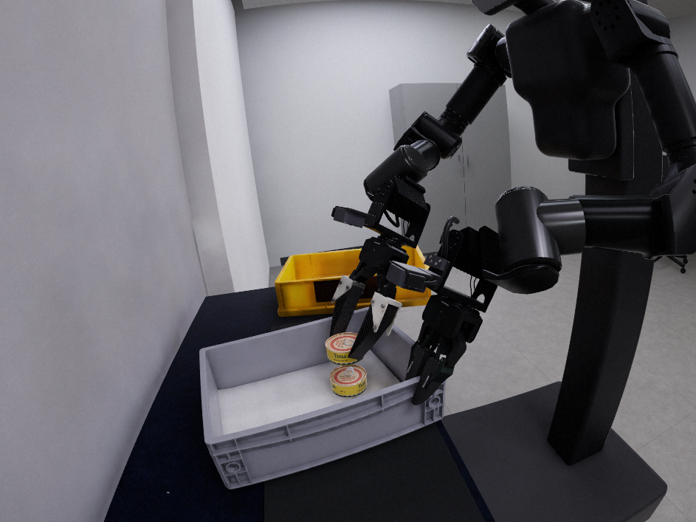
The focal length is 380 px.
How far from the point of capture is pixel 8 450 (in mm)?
295

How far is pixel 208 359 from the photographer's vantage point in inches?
28.21

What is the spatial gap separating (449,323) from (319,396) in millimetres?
329

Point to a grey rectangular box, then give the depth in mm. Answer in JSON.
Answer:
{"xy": [336, 427], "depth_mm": 535}

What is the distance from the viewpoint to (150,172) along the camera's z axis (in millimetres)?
1030

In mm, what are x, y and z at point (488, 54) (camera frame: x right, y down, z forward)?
(360, -527, 810)

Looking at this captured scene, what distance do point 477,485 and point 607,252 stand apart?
0.758 m

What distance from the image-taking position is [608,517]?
0.696 m

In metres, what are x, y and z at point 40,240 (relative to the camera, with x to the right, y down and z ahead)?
(-0.499, -0.037, 0.466)

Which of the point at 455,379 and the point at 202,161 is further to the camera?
the point at 455,379

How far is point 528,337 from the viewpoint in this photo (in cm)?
217.0

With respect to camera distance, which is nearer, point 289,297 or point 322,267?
point 289,297

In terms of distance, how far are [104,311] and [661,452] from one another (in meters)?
2.035

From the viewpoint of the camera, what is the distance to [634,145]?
63.4cm

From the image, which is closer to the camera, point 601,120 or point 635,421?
point 601,120

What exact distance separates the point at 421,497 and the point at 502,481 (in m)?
0.690

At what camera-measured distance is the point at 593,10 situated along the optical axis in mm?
418

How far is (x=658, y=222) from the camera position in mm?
373
